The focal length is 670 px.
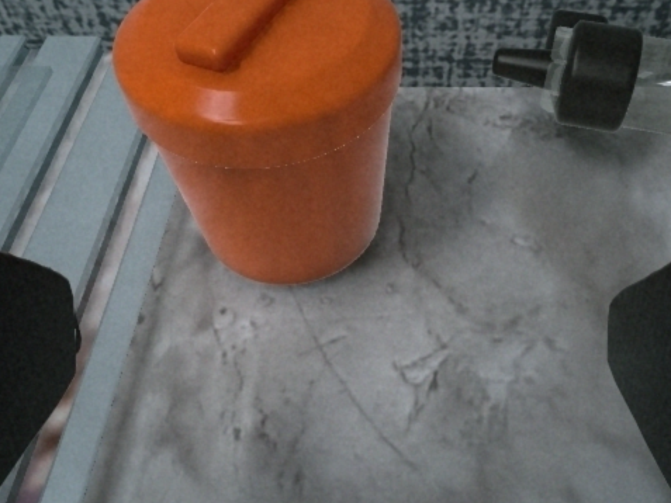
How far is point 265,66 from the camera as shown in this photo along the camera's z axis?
0.14m

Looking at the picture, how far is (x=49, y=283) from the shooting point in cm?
10.1

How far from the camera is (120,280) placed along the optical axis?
196 mm

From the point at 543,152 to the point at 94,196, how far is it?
14.4 centimetres

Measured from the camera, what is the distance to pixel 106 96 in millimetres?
246

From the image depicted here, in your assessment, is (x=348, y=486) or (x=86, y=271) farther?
(x=86, y=271)

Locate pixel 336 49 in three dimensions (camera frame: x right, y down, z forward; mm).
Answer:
(0, -42, 140)

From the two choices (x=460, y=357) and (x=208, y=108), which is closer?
(x=208, y=108)

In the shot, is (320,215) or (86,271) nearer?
(320,215)

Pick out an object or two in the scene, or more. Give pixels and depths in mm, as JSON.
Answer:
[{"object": "orange container", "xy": [266, 152], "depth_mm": 139}]

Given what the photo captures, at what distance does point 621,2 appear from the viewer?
24.7 cm

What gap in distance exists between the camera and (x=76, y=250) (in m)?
0.20

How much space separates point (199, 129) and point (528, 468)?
4.15 inches

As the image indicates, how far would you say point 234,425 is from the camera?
16.7cm

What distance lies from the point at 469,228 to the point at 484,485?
0.249ft

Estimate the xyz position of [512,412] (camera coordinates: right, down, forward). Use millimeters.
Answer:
(43, 39, 163)

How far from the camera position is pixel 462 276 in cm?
18.8

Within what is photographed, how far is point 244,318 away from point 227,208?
0.125 ft
